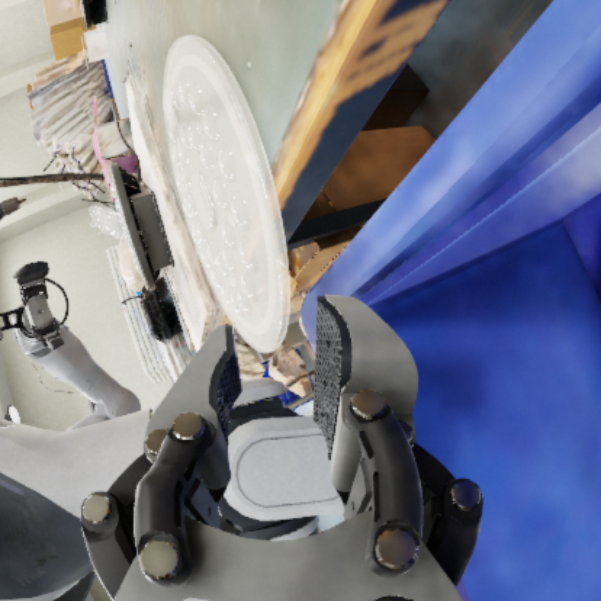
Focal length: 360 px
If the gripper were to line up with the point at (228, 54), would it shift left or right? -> Left, judging by the image.
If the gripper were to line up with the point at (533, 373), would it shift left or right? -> Right, judging by the image.
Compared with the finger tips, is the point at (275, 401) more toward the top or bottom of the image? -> The point at (275, 401) is nearer the bottom of the image than the finger tips.
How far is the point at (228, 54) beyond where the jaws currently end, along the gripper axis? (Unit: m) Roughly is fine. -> The point at (228, 54) is 0.06 m ahead.
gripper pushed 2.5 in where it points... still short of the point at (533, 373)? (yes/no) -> No.
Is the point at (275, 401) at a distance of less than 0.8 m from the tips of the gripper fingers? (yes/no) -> Yes.
